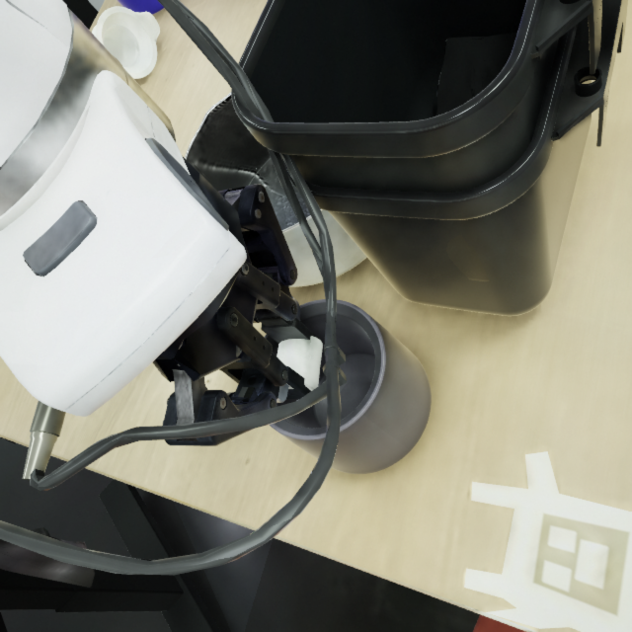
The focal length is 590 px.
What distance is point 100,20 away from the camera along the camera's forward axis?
0.641 meters

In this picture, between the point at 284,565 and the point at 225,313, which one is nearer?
the point at 225,313

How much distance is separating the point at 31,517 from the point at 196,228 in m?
1.603

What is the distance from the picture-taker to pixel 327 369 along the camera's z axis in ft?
0.721

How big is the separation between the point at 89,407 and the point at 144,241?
0.045 metres

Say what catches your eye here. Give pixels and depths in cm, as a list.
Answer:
- black bin (421, 267): 33.3 cm

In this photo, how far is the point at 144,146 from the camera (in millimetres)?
151

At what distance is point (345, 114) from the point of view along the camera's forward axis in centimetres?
33.3

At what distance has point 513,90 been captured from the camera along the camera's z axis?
8.01 inches

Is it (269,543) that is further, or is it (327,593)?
(269,543)

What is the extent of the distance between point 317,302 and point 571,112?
0.173m

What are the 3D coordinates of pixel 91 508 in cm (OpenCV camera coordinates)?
(-54.0, 46.2, 142.1)

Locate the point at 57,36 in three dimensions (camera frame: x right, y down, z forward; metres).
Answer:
(-0.066, -0.072, 0.152)

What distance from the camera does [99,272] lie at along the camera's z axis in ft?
0.474

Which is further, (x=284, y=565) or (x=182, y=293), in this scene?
(x=284, y=565)

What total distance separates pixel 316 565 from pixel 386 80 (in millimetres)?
989

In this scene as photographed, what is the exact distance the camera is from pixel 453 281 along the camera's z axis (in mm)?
339

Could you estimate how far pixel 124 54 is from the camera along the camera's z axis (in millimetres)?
707
